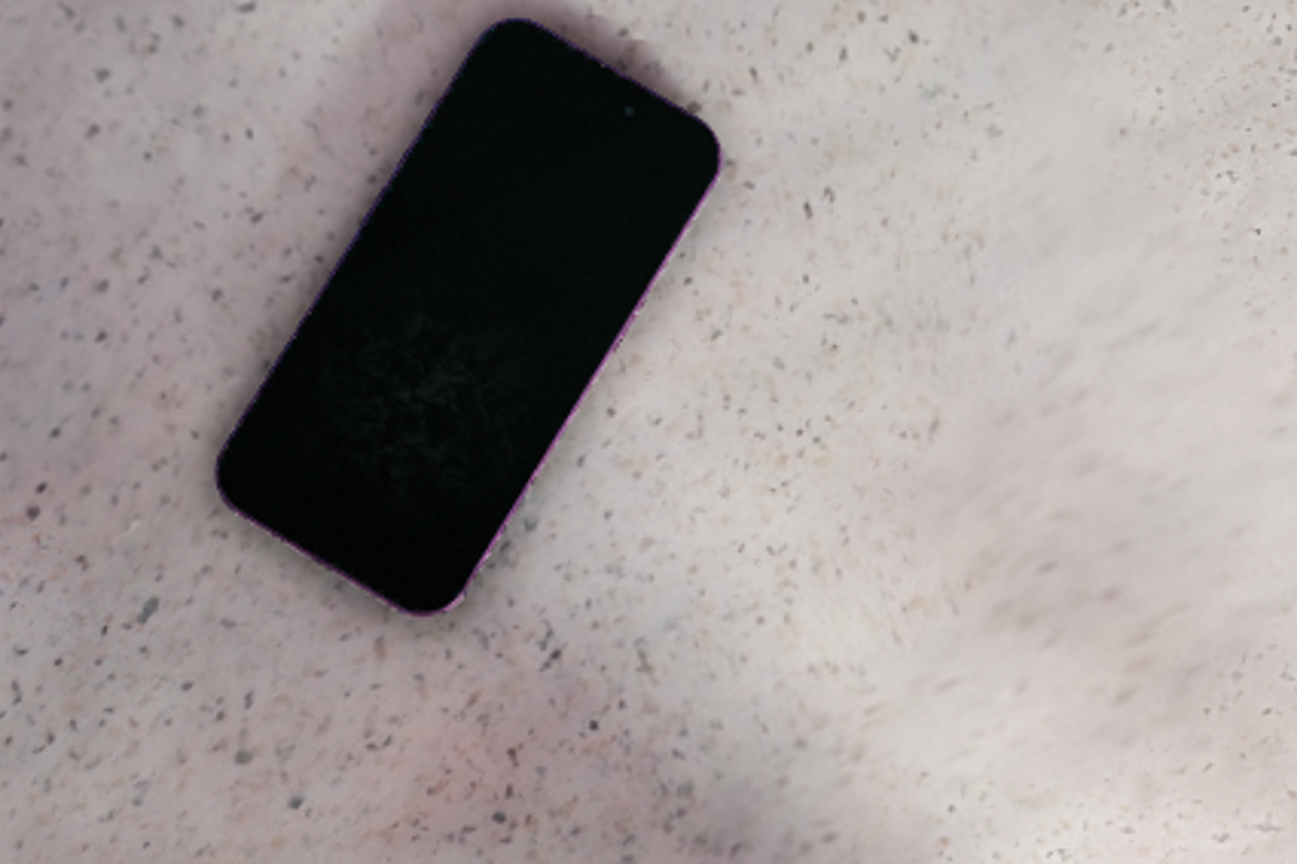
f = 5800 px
Side to side, the width of the black phone is about seven centimetres.
At its longest, the black phone measures roughly fifteen centimetres.
